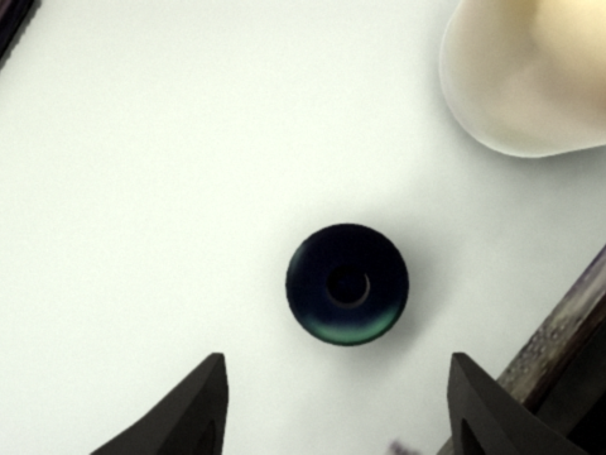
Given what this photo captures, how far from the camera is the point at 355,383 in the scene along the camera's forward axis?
0.189 m

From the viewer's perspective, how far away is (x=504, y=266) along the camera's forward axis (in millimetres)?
183

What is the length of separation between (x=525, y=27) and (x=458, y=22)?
0.050 metres

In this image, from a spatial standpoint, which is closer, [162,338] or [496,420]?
[496,420]

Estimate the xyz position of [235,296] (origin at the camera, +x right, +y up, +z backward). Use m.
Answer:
(-0.023, -0.023, -0.190)

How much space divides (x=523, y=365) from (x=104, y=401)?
14.4cm

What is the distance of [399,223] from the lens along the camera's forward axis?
185mm

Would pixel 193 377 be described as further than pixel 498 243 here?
No

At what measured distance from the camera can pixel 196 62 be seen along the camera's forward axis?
18.7 cm

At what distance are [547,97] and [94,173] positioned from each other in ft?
0.476

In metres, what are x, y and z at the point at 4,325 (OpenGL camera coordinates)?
(-0.101, -0.033, -0.196)

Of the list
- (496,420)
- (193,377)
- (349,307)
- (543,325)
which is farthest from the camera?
(543,325)

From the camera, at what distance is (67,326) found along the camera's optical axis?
194 mm

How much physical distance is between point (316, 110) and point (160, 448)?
0.409 feet

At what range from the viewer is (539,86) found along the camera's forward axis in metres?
0.108

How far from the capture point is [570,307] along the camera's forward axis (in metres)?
0.182

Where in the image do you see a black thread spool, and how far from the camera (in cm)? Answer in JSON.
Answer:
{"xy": [345, 282], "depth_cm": 16.1}

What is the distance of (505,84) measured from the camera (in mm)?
122
